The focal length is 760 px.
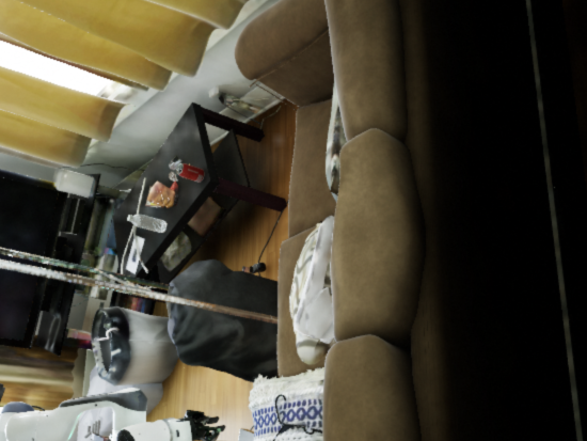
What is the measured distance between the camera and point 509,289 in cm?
208.9

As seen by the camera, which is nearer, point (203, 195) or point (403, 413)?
point (403, 413)

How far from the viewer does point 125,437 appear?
210.8 cm

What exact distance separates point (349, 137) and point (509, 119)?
0.545 metres

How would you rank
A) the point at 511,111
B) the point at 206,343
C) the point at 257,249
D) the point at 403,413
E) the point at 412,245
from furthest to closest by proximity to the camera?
1. the point at 257,249
2. the point at 206,343
3. the point at 511,111
4. the point at 412,245
5. the point at 403,413

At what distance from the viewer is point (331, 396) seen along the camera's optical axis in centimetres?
185.5

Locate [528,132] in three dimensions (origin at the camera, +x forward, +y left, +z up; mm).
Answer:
(2370, -728, 271)

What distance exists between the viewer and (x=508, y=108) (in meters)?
2.338

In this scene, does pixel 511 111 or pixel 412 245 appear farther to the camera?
pixel 511 111

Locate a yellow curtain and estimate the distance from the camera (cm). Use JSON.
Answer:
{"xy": [70, 129], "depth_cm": 378.8}

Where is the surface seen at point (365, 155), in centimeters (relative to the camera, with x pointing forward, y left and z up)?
(199.7, -18.9, 17.0)

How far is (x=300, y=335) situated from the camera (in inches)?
88.65

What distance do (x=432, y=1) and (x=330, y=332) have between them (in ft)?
3.314

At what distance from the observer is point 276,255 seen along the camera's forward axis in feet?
12.224

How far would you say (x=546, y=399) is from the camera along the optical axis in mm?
2056

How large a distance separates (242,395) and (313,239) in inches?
60.41

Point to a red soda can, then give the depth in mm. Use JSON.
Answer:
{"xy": [187, 170], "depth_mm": 3498}

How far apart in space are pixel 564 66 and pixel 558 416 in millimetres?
1180

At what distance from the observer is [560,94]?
251.1 centimetres
